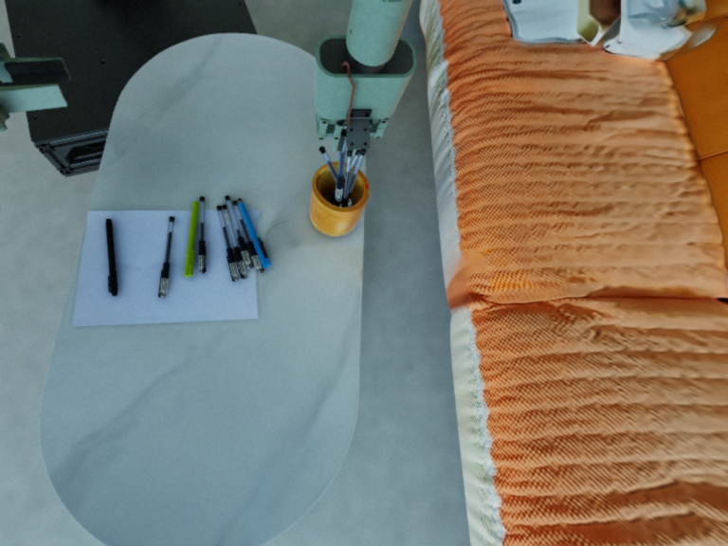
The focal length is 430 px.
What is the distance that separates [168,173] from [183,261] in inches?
7.10

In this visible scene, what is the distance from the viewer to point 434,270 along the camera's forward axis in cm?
134.5

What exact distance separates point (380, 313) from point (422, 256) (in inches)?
9.03

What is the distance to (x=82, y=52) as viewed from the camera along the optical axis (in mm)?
987

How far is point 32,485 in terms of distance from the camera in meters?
1.024

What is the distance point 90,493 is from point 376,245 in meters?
0.927

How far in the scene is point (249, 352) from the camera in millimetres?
734

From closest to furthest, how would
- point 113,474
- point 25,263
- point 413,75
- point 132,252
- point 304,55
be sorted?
point 113,474 < point 132,252 < point 304,55 < point 25,263 < point 413,75

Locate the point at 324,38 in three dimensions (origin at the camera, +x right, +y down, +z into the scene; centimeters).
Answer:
(-3.8, -22.8, 42.2)

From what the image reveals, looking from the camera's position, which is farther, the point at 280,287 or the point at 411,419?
the point at 411,419

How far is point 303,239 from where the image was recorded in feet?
2.669

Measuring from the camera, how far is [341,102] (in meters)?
0.470

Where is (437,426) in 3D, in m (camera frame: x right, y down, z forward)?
(0.202, 0.421, 1.196)

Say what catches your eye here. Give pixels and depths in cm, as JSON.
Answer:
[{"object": "white paper sheet", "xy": [140, 267], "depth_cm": 75.2}]

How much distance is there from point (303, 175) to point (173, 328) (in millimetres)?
370

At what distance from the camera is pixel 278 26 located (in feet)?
5.148

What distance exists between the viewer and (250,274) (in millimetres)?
776

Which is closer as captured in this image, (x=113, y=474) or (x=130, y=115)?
(x=113, y=474)
